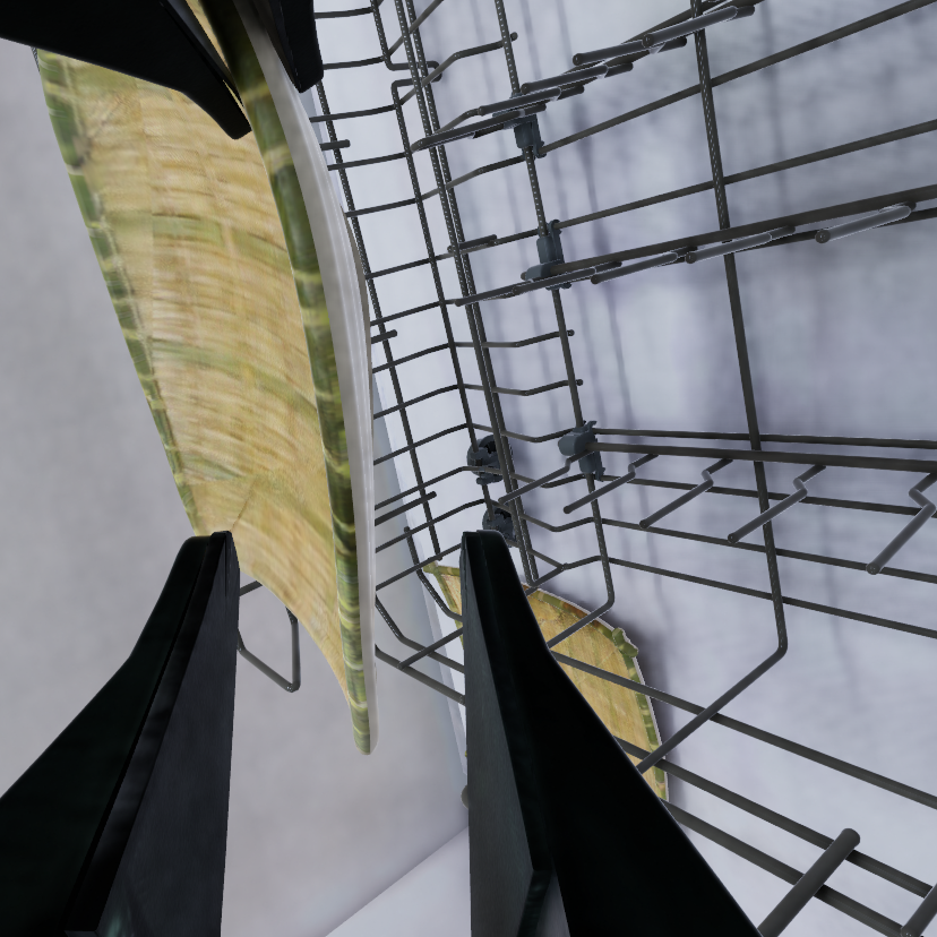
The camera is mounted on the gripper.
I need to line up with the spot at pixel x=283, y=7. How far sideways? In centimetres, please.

1.0 centimetres to the left.

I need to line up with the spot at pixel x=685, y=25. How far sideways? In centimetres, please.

10.4 centimetres to the right.

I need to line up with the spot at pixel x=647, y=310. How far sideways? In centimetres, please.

15.1 centimetres to the right.

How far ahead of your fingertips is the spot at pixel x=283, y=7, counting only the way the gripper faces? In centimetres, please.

It's 3.6 centimetres.

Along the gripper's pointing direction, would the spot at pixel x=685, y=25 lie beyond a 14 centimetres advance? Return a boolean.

True

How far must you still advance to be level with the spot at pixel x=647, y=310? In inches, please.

11.7 inches.

